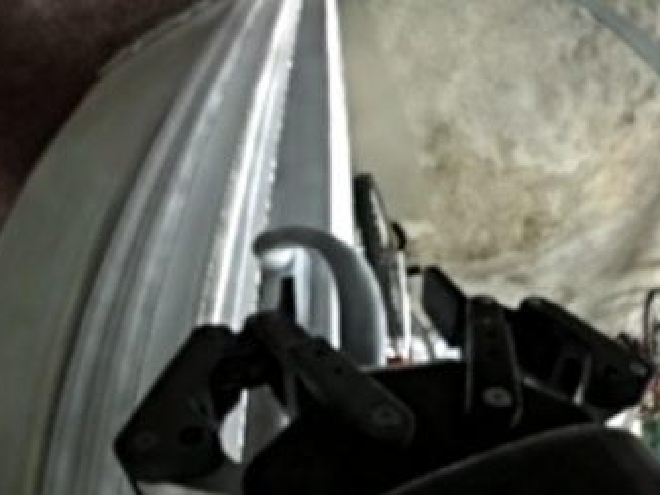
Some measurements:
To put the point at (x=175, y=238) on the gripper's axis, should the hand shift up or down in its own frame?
down
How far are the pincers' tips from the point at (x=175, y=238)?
184 millimeters
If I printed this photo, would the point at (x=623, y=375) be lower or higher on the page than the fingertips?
lower
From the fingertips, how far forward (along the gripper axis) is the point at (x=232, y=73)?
352 millimeters
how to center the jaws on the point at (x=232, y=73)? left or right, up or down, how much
left: 105 millimeters / up: 145 millimeters
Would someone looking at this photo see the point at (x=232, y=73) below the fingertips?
no
